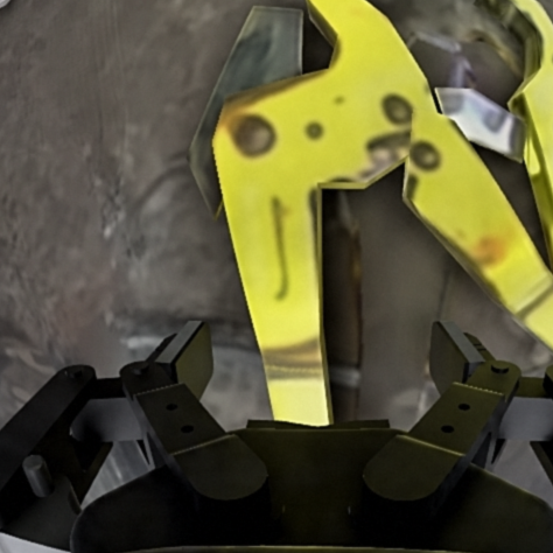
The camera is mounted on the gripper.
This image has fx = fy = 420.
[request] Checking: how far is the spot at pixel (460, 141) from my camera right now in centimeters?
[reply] 13 centimeters.
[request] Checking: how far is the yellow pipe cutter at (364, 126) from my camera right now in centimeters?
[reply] 13 centimeters.
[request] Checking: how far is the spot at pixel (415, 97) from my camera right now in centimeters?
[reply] 13 centimeters.
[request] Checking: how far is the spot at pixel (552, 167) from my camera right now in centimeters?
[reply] 13 centimeters.
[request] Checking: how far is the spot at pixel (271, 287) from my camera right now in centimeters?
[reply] 15 centimeters.
